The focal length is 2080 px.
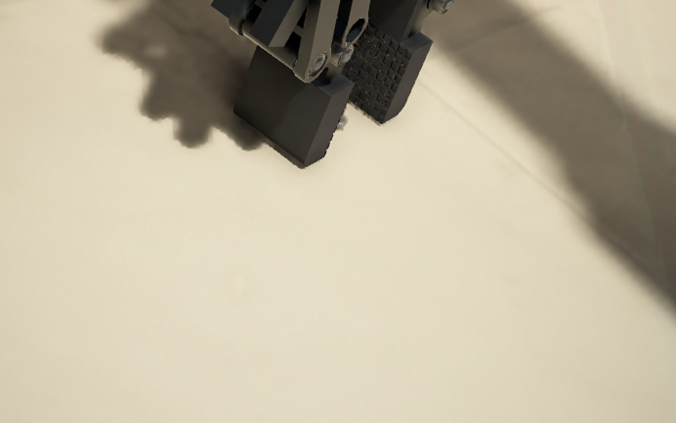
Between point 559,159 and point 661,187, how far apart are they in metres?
0.023

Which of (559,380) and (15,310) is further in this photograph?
(559,380)

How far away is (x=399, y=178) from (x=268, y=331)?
0.059 meters

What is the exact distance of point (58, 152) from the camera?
1.213 ft

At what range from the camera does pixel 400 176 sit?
399mm

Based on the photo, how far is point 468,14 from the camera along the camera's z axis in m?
0.455

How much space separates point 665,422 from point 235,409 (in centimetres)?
8.2

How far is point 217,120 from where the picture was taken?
1.290 ft

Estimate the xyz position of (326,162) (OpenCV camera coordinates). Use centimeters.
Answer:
(-0.2, -0.9, 39.5)

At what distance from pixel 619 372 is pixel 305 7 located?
0.088 m

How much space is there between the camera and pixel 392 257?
14.93 inches

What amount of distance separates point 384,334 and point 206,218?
0.125 ft

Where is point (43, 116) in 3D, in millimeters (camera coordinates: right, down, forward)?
(-53, -17, 376)

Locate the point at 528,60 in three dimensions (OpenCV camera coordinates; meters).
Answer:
(0.041, -0.033, 0.449)

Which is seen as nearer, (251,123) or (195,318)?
(195,318)

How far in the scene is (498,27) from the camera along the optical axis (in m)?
0.455

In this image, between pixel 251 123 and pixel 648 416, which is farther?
pixel 251 123

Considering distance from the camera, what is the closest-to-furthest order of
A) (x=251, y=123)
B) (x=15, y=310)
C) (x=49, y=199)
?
1. (x=15, y=310)
2. (x=49, y=199)
3. (x=251, y=123)

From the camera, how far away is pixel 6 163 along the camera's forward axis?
362 mm

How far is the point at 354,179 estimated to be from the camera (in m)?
0.394

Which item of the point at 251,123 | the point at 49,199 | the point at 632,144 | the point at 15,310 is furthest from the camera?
the point at 632,144

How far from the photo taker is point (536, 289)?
38.6 centimetres
